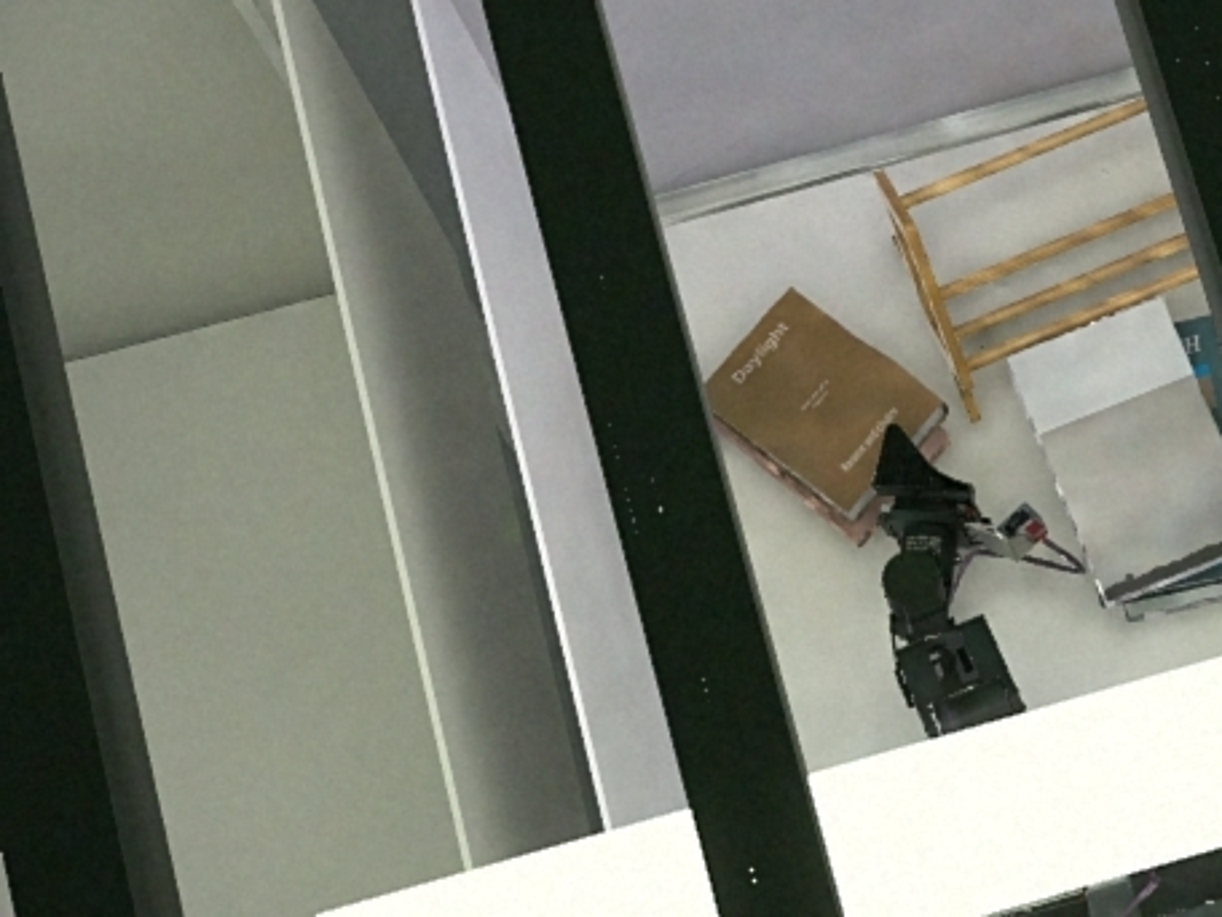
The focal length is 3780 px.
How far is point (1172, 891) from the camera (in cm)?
376.8
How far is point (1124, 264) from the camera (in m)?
3.92
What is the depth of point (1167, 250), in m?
3.92
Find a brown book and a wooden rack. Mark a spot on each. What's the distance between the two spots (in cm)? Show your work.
Brown book: pixel (802, 368), depth ≈ 384.4 cm
Wooden rack: pixel (896, 215), depth ≈ 375.3 cm
Difference in the image plane ≈ 18.3 cm
Depth difference = 384.4 - 375.3 = 9.1 cm
Distance = sqrt(difference in the image plane^2 + depth difference^2) = sqrt(18.3^2 + 9.1^2) = 20.4 cm
